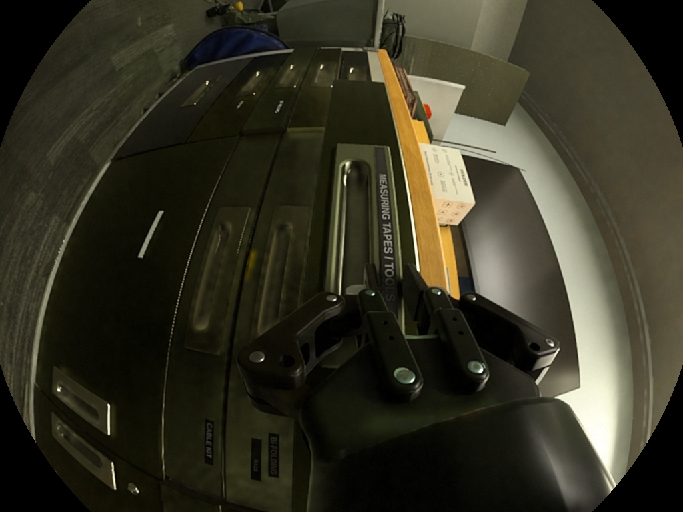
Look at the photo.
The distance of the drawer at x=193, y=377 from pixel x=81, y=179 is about 0.775 m.
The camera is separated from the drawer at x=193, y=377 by 0.228 m.
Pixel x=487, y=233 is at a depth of 1.085 m.
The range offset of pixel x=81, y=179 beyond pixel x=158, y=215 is 0.104 m.
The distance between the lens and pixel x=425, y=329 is 0.122 m.
